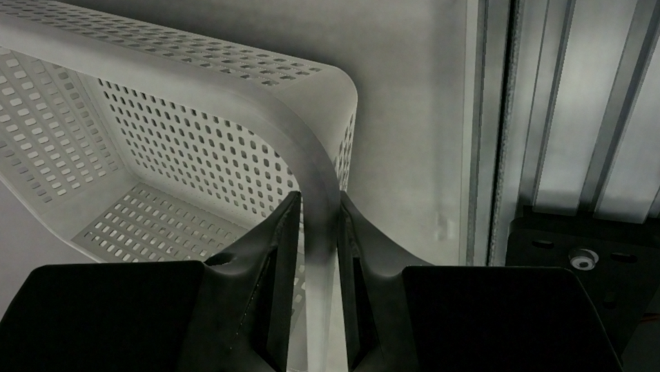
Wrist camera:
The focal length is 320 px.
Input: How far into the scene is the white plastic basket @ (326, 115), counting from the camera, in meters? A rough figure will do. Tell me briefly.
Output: I'd say 0.14 meters.
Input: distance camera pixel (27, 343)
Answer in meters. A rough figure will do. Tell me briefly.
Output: 0.03 meters from the camera.
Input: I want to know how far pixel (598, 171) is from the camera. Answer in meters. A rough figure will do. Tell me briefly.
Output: I'd estimate 0.18 meters.
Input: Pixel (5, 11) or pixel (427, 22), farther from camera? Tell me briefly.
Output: Probably pixel (5, 11).
